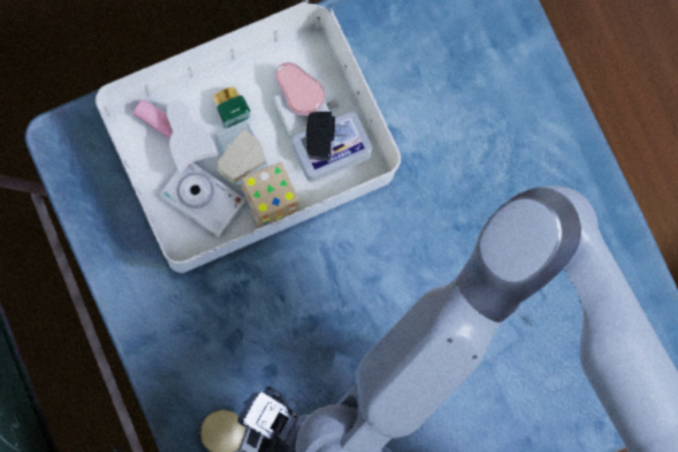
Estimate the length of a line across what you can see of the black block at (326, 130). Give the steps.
Real size ≈ 6.3 cm
Edge pixels: (326, 111), (326, 161)
Size in the image = 161 - 111 = 50 px
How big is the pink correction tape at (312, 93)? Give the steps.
Real size ≈ 7.1 cm
Edge pixels: (289, 62), (312, 111)
Size in the image = sqrt((312 - 289)^2 + (111 - 62)^2) = 54 px
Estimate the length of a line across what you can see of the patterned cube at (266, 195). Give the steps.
Real size ≈ 6.1 cm
Edge pixels: (248, 203), (292, 184)
Size in the image = sqrt((292 - 248)^2 + (203 - 184)^2) = 48 px
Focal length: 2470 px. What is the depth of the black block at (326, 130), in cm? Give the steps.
Depth = focal length * real size / size in the image = 2470 * 6.3 / 50 = 311.2 cm
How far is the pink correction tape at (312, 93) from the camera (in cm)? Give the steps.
Depth = focal length * real size / size in the image = 2470 * 7.1 / 54 = 324.8 cm
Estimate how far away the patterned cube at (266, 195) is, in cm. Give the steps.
Depth = focal length * real size / size in the image = 2470 * 6.1 / 48 = 313.9 cm
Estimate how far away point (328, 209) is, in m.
3.135
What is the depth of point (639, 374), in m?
2.592
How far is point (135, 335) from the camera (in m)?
3.099
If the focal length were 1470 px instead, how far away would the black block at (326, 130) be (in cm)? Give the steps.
Depth = focal length * real size / size in the image = 1470 * 6.3 / 50 = 185.2 cm
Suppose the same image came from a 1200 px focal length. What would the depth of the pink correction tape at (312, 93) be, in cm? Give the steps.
Depth = focal length * real size / size in the image = 1200 * 7.1 / 54 = 157.8 cm
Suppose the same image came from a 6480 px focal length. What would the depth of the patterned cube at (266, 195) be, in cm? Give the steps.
Depth = focal length * real size / size in the image = 6480 * 6.1 / 48 = 823.5 cm
